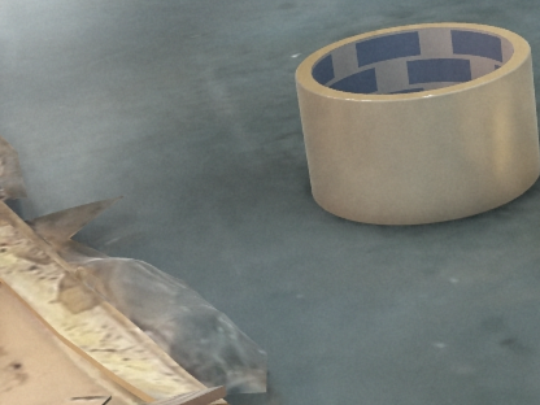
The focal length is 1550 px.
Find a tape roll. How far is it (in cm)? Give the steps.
Pixel: (388, 165)
Edges: (303, 138), (535, 109)
Size in the image = sqrt((535 - 303)^2 + (138 - 109)^2) = 234 px
True size ≈ 8.4 cm
Distance from the camera = focal length * true size / size in the image = 1550 * 8.4 / 234 = 55.6 cm
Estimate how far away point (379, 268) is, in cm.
51.5
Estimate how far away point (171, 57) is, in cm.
76.2
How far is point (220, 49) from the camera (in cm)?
76.5
